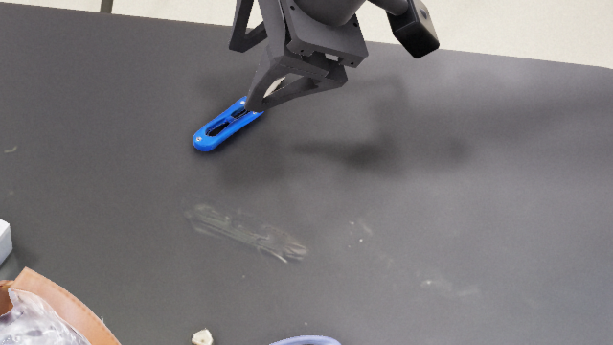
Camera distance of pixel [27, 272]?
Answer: 114 centimeters.
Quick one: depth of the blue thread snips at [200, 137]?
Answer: 150 centimeters.
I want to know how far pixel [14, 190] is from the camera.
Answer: 148 centimeters.
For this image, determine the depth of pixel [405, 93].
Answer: 155 centimeters.
